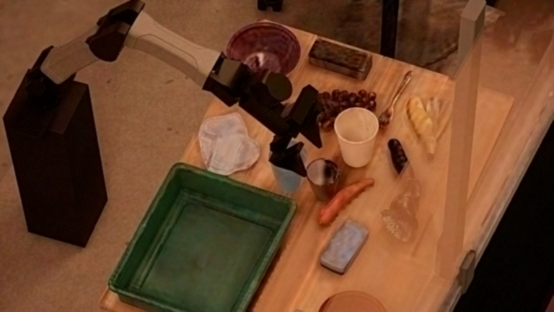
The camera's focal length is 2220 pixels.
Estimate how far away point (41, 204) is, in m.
4.961
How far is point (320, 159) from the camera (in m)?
4.537
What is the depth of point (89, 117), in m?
4.835
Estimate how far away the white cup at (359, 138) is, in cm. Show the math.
Physical size: about 12.4 cm
Edge pixels: (351, 108), (367, 163)
Size in the image = sqrt((367 - 351)^2 + (163 - 108)^2) = 57 px
Distance from the camera = focal length * physical size / size in the image = 2220 * 12.4 / 57 = 482.9 cm
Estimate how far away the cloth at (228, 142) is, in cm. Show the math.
Physical size: about 10.5 cm
Edge pixels: (201, 152), (248, 136)
Size in the image = sqrt((248 - 201)^2 + (152 - 136)^2) = 50 px
Distance from the camera = focal length * physical size / size in the image = 2220 * 10.5 / 50 = 466.2 cm
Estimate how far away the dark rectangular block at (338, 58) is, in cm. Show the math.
Physical size: about 13.5 cm
Edge pixels: (310, 50), (370, 68)
Size in the image = sqrt((370 - 310)^2 + (68 - 50)^2) = 63 px
Distance from the camera = focal length * physical size / size in the image = 2220 * 13.5 / 63 = 475.7 cm
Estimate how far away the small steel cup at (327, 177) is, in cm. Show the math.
Physical size: about 6.4 cm
Edge pixels: (309, 184), (339, 174)
Size in the image = sqrt((339 - 309)^2 + (184 - 174)^2) = 32 px
Distance from the camera = focal length * physical size / size in the image = 2220 * 6.4 / 32 = 444.0 cm
